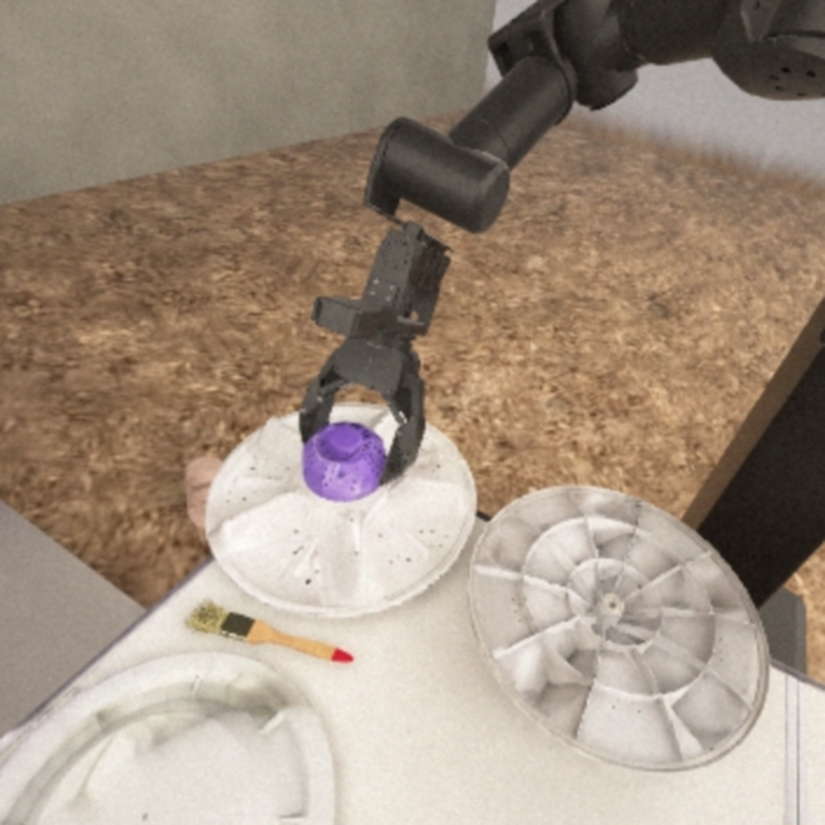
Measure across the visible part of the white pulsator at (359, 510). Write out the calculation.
Physical size ≈ 31.1 cm
Endpoints: (205, 510), (476, 510)
Apparent size = 476 - 205 = 271 px
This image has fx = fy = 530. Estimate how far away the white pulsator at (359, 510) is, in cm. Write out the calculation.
Depth = focal length · physical size / apparent size = 530 · 31.1 / 271 = 60.8 cm
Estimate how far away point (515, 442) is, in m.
1.84
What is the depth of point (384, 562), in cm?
58.1
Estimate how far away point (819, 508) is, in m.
0.72
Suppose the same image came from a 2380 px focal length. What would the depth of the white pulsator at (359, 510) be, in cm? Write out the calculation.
Depth = focal length · physical size / apparent size = 2380 · 31.1 / 271 = 273.1 cm
